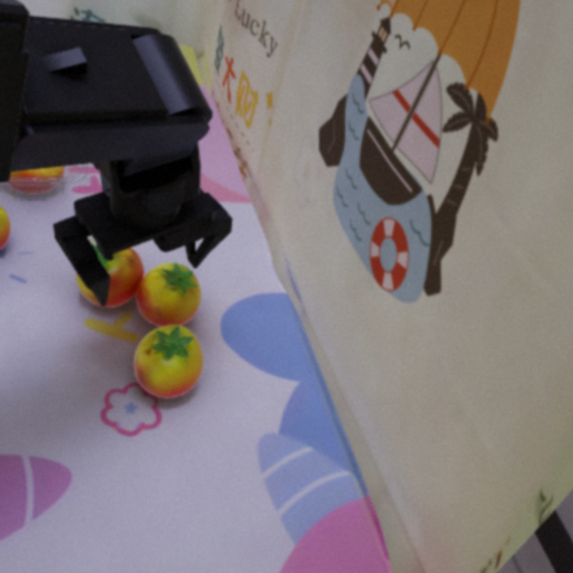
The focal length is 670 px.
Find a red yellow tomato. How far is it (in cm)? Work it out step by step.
Position in the image: (172, 349)
Opposite edges: (168, 325), (168, 398)
Size in the image = 398 - 325 = 73 px
Real size ≈ 7.2 cm
Distance = focal length * real size / size in the image = 670 * 7.2 / 73 = 66.1 cm
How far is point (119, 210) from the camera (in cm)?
54.4
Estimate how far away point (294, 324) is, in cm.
79.6
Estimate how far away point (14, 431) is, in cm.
61.7
